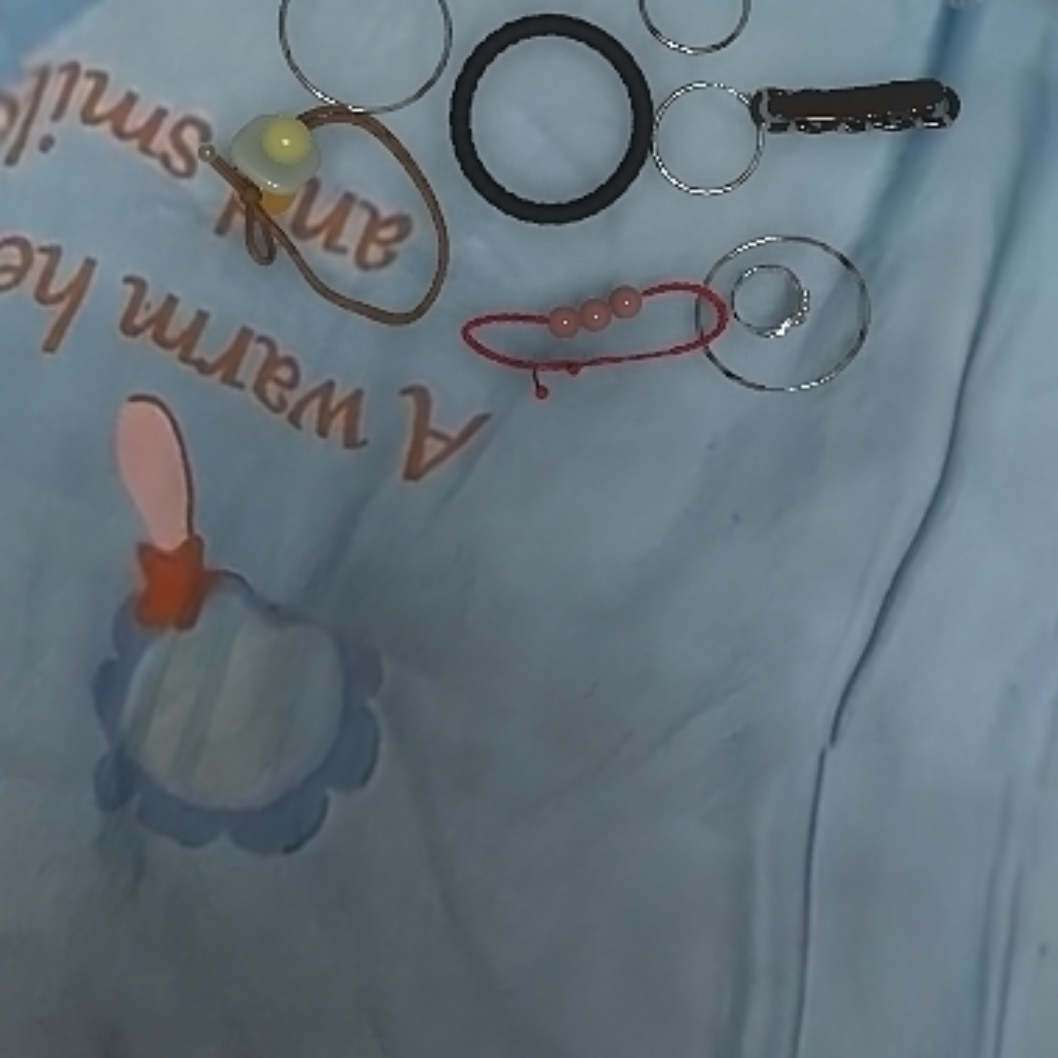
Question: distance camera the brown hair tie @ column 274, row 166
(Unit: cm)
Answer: 39.7 centimeters

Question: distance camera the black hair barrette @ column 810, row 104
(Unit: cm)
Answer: 42.8 centimeters

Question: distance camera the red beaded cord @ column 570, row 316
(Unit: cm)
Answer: 42.0 centimeters

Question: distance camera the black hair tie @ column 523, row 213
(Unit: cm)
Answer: 42.5 centimeters

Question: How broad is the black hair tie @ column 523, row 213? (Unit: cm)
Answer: 5.4 centimeters

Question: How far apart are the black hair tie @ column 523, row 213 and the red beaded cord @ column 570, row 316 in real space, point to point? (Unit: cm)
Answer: 3.1 centimeters

